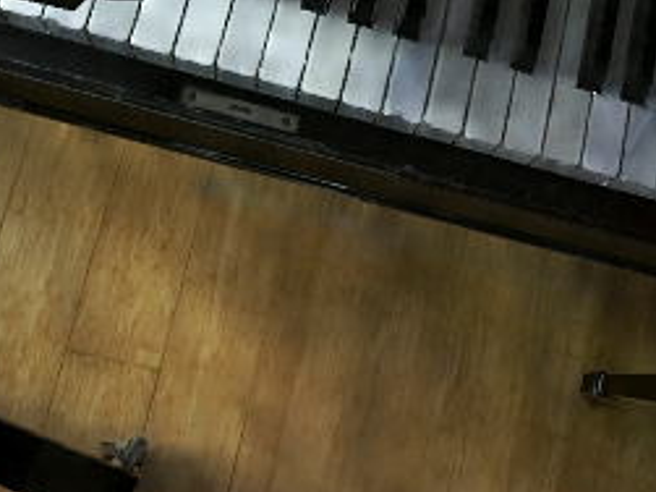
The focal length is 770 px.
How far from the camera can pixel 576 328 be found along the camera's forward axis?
120.3cm

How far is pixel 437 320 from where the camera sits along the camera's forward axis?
1178 mm

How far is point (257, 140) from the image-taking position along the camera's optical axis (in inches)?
17.29

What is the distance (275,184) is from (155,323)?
10.85 inches

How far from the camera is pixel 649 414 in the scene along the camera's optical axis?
119.5cm

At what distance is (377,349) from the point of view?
115.9cm

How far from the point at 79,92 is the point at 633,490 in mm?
1069

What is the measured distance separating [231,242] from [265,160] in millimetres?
689

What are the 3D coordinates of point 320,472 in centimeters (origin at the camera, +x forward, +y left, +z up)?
(112.0, 1.1, -33.3)

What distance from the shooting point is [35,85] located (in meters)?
0.439

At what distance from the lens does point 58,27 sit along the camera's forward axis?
420 mm

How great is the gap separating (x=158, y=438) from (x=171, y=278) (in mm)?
231

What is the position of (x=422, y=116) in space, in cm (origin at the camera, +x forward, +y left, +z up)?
(43.6, -5.4, 7.3)

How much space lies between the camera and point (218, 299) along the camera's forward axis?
1142mm

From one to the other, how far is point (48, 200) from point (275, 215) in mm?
334

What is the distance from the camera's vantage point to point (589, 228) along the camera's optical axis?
0.453 meters

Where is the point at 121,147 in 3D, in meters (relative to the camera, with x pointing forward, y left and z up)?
(1.160, 0.310, 0.147)

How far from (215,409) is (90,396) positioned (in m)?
0.179
